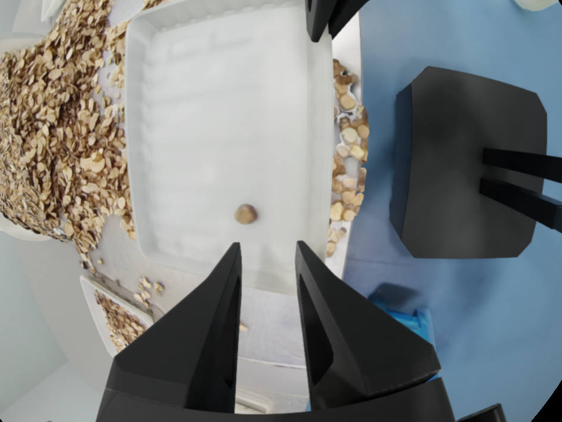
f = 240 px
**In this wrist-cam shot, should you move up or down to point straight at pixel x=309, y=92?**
up

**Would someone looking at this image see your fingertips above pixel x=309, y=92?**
no

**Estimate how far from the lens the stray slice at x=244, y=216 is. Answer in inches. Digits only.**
6

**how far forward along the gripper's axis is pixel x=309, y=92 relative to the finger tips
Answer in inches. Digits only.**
2

